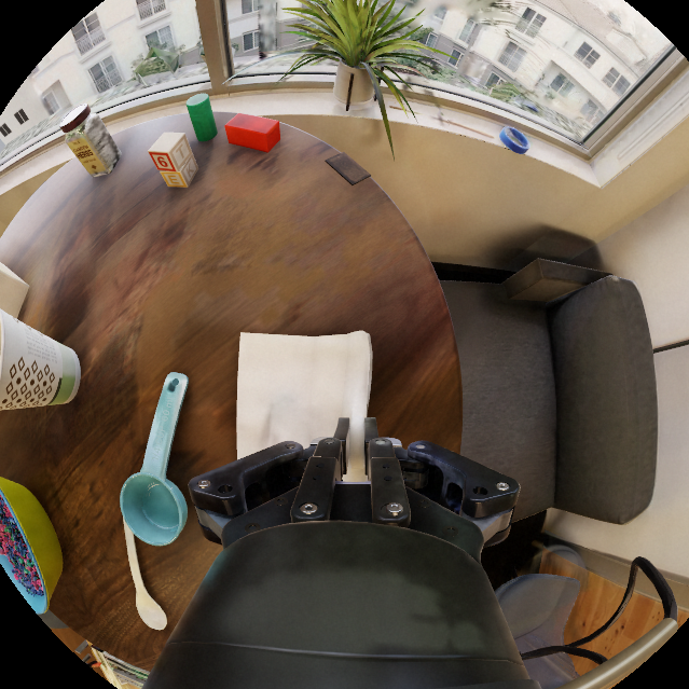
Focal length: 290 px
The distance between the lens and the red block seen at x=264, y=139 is 0.262 m.
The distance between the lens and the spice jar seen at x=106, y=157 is 0.239 m.
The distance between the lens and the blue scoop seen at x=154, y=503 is 0.199 m.
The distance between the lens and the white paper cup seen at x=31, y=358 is 0.142 m.
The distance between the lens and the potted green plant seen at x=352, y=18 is 0.315 m.
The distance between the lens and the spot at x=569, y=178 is 0.643 m.
